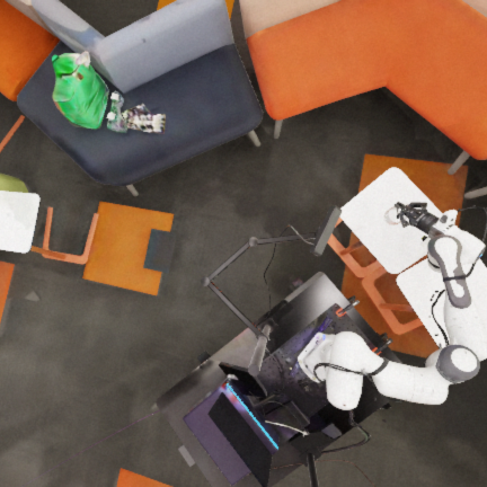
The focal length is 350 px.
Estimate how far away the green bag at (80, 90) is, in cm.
199.5
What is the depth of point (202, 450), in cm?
162.8
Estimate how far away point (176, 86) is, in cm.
216.1
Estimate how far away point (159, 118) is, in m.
2.164
